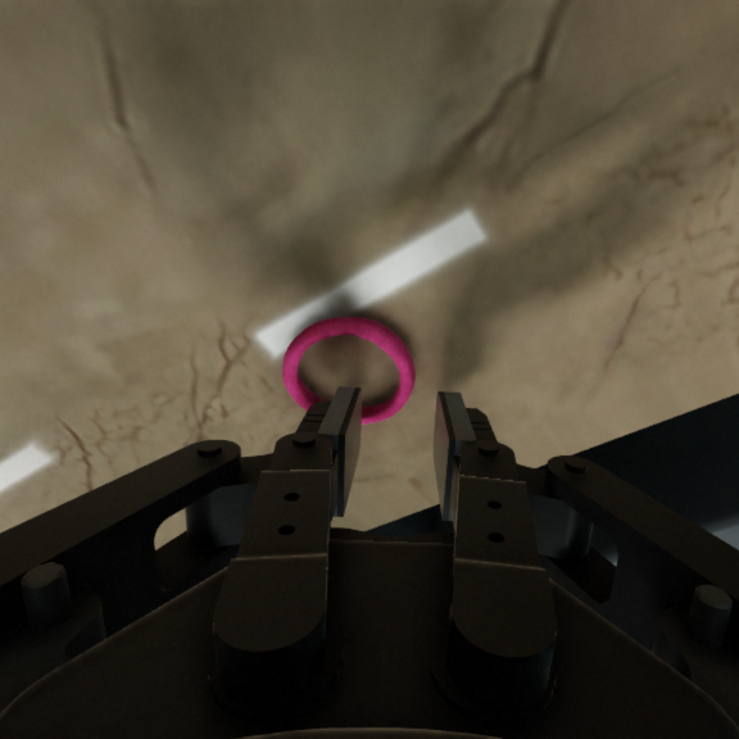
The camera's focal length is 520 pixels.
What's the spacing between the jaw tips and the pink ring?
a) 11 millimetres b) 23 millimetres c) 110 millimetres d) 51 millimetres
b
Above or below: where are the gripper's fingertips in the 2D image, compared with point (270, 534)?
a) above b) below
a
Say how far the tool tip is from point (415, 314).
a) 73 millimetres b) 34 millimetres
b
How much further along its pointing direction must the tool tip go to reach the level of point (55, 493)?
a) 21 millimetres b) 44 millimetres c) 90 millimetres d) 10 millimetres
b
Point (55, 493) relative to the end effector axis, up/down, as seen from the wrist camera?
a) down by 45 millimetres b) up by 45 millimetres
a
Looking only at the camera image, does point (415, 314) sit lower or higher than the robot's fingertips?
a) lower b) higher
b
